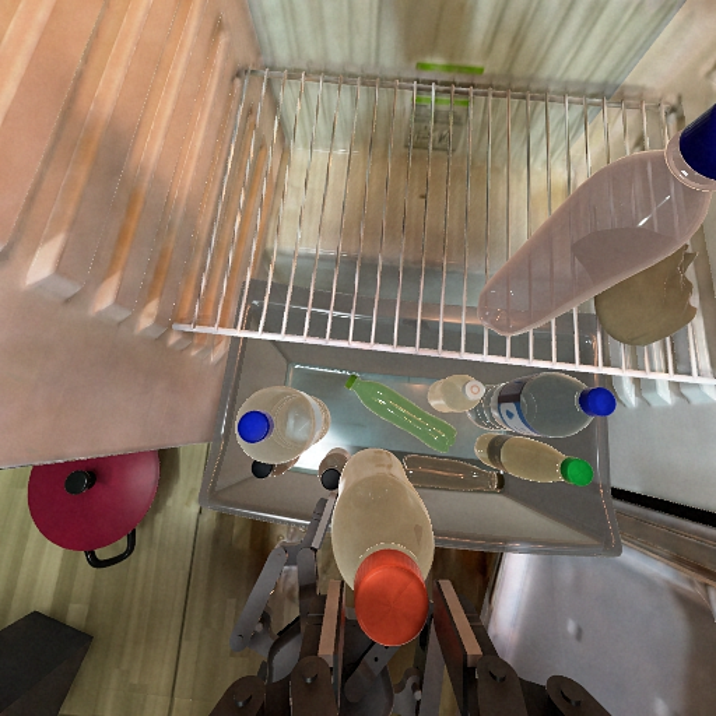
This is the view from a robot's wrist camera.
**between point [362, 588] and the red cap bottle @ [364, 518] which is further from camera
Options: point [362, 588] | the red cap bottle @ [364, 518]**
the red cap bottle @ [364, 518]

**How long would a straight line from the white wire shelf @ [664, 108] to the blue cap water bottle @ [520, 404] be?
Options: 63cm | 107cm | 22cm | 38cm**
38cm

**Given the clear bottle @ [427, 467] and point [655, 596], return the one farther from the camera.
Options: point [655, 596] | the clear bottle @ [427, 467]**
the clear bottle @ [427, 467]

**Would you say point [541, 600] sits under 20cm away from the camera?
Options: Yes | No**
No

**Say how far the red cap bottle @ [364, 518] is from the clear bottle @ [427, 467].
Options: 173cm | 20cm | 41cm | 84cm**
41cm

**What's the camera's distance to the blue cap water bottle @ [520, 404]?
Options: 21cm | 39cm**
39cm

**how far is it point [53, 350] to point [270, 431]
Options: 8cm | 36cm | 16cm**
16cm

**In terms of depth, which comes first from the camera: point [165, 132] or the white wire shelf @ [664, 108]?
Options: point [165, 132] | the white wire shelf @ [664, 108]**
point [165, 132]

